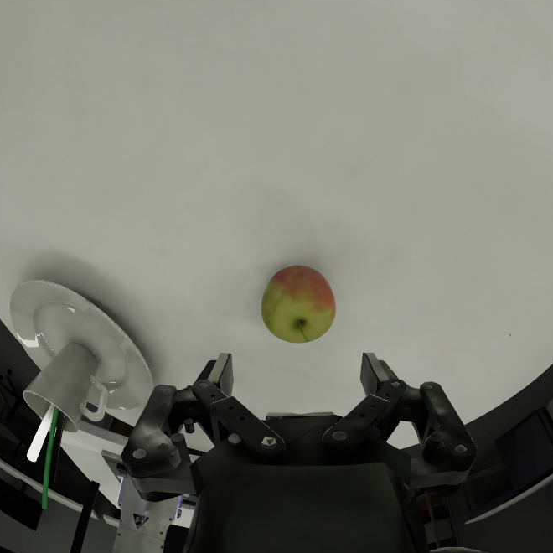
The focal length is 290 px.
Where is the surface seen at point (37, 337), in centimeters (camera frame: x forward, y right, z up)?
(35.0, -37.8, -9.5)

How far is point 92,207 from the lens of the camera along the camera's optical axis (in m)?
0.261

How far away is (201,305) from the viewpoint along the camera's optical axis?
32.0 cm

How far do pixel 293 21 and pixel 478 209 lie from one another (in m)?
0.247

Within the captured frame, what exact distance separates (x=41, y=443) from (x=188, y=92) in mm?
464

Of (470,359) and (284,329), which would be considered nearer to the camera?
(284,329)

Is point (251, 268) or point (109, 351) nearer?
point (251, 268)

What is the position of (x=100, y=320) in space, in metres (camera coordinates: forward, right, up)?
(0.311, -0.215, -0.053)

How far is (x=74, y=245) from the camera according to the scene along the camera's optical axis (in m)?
0.284

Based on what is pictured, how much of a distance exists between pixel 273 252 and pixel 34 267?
32.5 cm

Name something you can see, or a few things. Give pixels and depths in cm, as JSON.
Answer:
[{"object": "white plate", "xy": [127, 380], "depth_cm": 38.0}, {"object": "white cup", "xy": [64, 379], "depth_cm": 29.0}, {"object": "green straw", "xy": [52, 437], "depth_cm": 27.9}]

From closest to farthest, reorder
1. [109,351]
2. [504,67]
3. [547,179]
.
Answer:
[504,67], [547,179], [109,351]

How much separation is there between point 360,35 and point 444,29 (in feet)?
0.262

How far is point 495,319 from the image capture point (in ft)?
1.049

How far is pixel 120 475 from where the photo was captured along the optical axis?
0.532 metres

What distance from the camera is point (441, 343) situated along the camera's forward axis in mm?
342

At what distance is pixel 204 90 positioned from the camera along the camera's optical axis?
205mm

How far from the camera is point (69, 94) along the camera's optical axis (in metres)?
0.198
